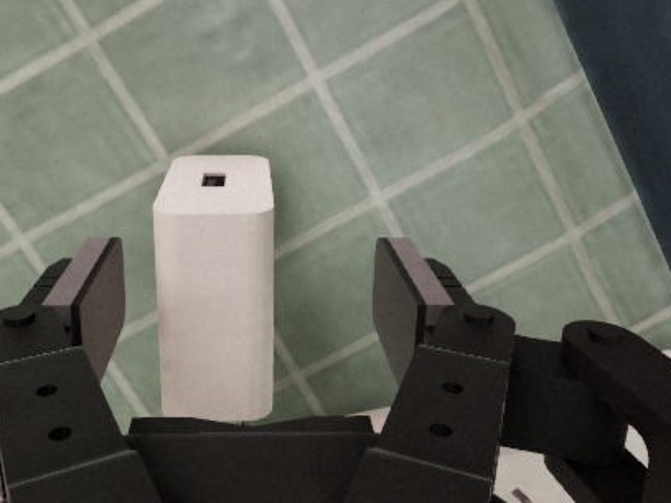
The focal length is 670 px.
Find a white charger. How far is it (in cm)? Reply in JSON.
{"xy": [198, 376], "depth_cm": 14.6}
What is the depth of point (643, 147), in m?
0.191
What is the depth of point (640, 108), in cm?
18.8
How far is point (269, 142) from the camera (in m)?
0.185
